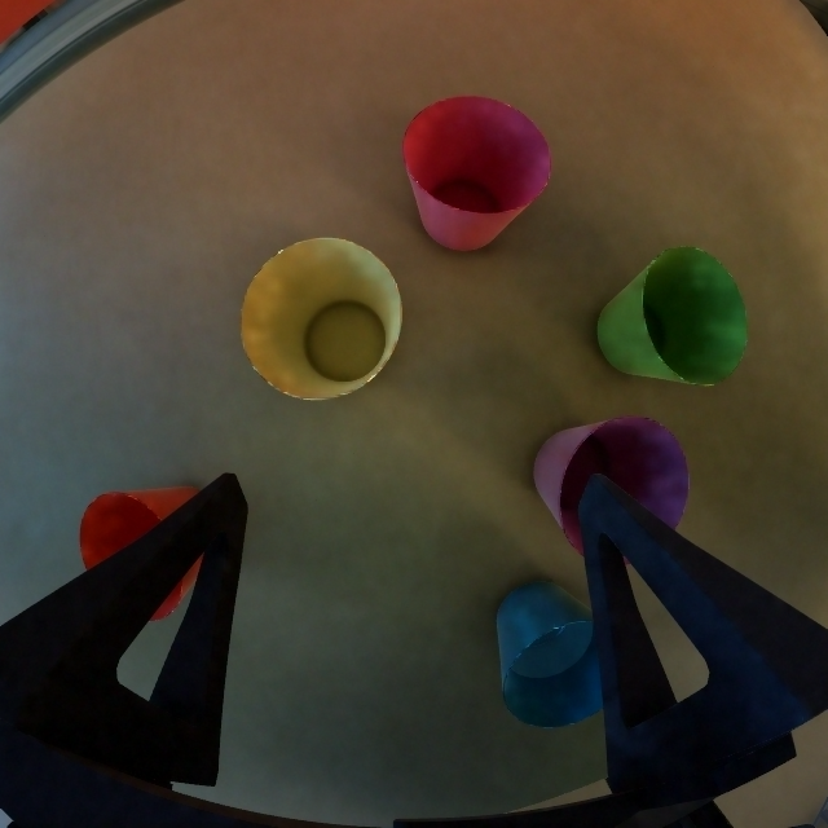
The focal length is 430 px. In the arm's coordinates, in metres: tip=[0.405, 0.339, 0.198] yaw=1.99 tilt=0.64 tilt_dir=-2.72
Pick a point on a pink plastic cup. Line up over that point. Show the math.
Pink plastic cup: at (475, 197)
Going straight down, the gripper lands at: (412, 439)
Offset right in the image ≈ 0.042 m
Offset up in the image ≈ 0.163 m
Image right, in the arm's axes = (cos(yaw), sin(yaw)) = (cos(1.99), sin(1.99)) = (-0.407, 0.913)
Image up, in the arm's axes = (-sin(yaw), cos(yaw)) = (-0.913, -0.407)
Move = offset right · image right + offset up · image up = 0.042 · (-0.407, 0.913) + 0.163 · (-0.913, -0.407) = (-0.166, -0.028) m
Goal = tip + move = (0.405, 0.339) + (-0.166, -0.028) = (0.239, 0.311) m
Distance to move = √((-0.166)² + (-0.028)²) = 0.168 m
Already lined up (within 0.02 m)? 0.168 ≥ 0.02, so no
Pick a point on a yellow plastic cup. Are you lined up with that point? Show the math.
Yellow plastic cup: at (348, 313)
Going straight down, the gripper lands at: (412, 439)
Offset right in the image ≈ -0.040 m
Offset up in the image ≈ 0.079 m
Image right, in the arm's axes = (cos(yaw), sin(yaw)) = (cos(1.99), sin(1.99)) = (-0.407, 0.913)
Image up, in the arm's axes = (-sin(yaw), cos(yaw)) = (-0.913, -0.407)
Move = offset right · image right + offset up · image up = -0.040 · (-0.407, 0.913) + 0.079 · (-0.913, -0.407) = (-0.056, -0.069) m
Goal = tip + move = (0.405, 0.339) + (-0.056, -0.069) = (0.349, 0.270) m
Distance to move = √((-0.056)² + (-0.069)²) = 0.089 m
Lined up (within 0.02 m)? 0.089 ≥ 0.02, so no
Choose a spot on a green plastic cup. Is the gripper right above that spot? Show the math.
Green plastic cup: at (699, 346)
Going straight down, the gripper lands at: (412, 439)
Offset right in the image ≈ 0.179 m
Offset up in the image ≈ 0.060 m
Image right, in the arm's axes = (cos(yaw), sin(yaw)) = (cos(1.99), sin(1.99)) = (-0.407, 0.913)
Image up, in the arm's axes = (-sin(yaw), cos(yaw)) = (-0.913, -0.407)
Move = offset right · image right + offset up · image up = 0.179 · (-0.407, 0.913) + 0.060 · (-0.913, -0.407) = (-0.128, 0.139) m
Goal = tip + move = (0.405, 0.339) + (-0.128, 0.139) = (0.277, 0.478) m
Distance to move = √((-0.128)² + 0.139²) = 0.189 m
Lined up (within 0.02 m)? 0.189 ≥ 0.02, so no
